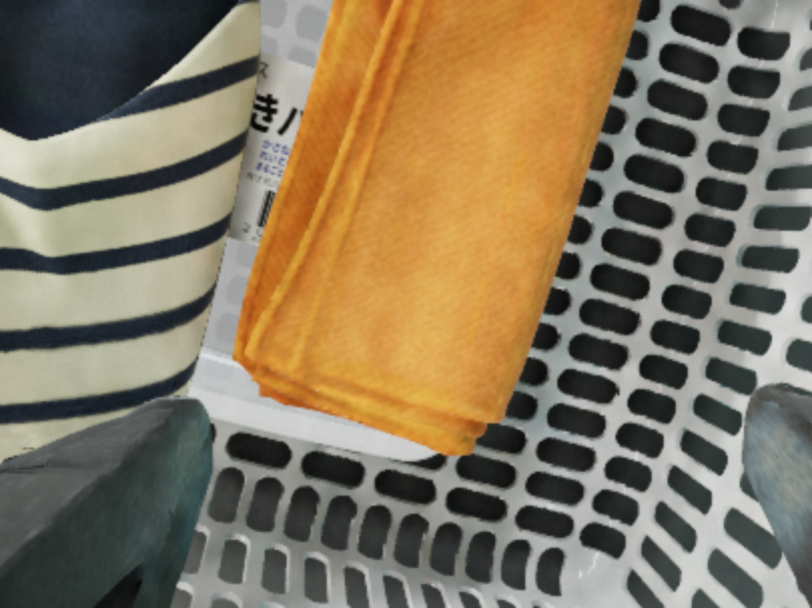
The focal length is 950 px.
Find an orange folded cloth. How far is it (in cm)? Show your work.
Location: (347, 314)
Edges: (291, 149), (567, 235)
Span in the image = √((567 − 291)² + (235 − 149)²) = 289 px
Physical span ≈ 7.8 cm
Distance = focal length × physical span / span in the image = 950 × 7.8 / 289 = 25.6 cm
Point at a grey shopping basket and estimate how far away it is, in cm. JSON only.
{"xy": [580, 580], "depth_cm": 38.2}
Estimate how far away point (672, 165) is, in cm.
37.5
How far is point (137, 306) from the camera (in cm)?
24.2
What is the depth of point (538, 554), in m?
0.383
